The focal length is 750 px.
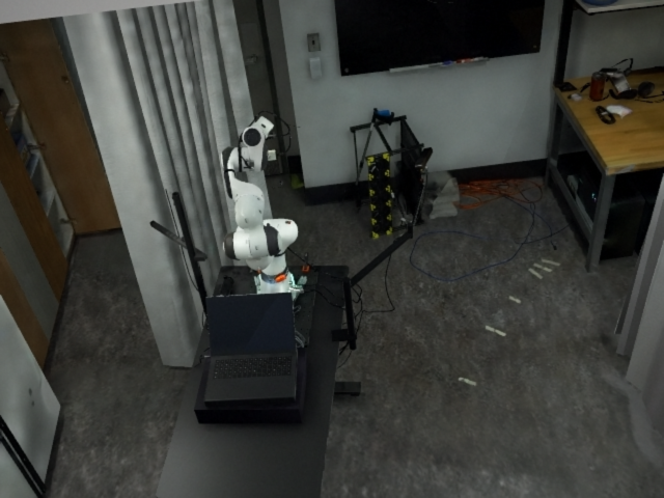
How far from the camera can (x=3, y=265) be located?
3800 mm

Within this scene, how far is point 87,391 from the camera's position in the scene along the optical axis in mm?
4149

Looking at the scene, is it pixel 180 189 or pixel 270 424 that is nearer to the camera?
pixel 270 424

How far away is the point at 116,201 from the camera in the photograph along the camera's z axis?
3.490 m

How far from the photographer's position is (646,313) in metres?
3.554

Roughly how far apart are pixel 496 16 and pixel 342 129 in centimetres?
114.4

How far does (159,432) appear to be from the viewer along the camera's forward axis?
3.917 meters

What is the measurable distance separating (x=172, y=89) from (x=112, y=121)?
1.020ft

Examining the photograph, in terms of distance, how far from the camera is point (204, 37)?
2981 millimetres

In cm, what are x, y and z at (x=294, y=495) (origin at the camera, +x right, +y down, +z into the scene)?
(-13.2, 86.2, 263.2)

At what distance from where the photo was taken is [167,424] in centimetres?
394.6

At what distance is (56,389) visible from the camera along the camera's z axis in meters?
4.176

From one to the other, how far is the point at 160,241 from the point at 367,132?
1.753 meters

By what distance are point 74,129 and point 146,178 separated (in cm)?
134.7

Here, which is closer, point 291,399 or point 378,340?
point 291,399

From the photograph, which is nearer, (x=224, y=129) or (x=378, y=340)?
(x=224, y=129)

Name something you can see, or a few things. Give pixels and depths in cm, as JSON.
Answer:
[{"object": "brown wooden panel", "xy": [55, 115], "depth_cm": 439.8}, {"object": "black box", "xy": [294, 412], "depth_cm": 280.7}, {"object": "laptop", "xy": [267, 342], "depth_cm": 294.4}, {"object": "tall wooden panel", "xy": [11, 234], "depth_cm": 394.5}]

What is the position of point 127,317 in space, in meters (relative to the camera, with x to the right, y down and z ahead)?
(-1.235, 0.416, 4.533)
